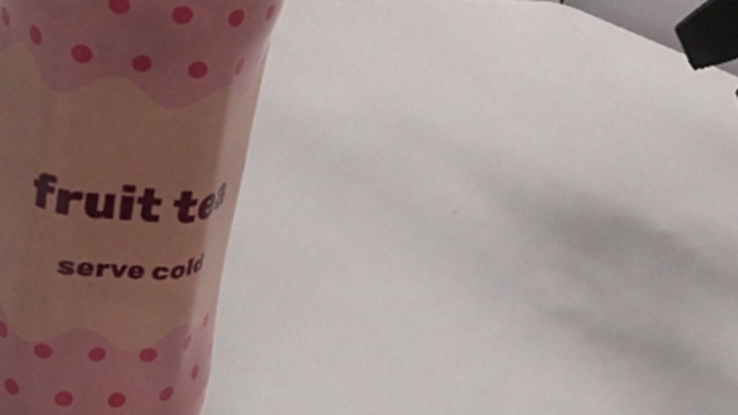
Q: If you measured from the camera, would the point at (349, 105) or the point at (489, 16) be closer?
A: The point at (349, 105).
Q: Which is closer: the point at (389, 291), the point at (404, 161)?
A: The point at (389, 291).
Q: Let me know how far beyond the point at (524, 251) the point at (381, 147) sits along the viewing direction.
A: 80 mm.
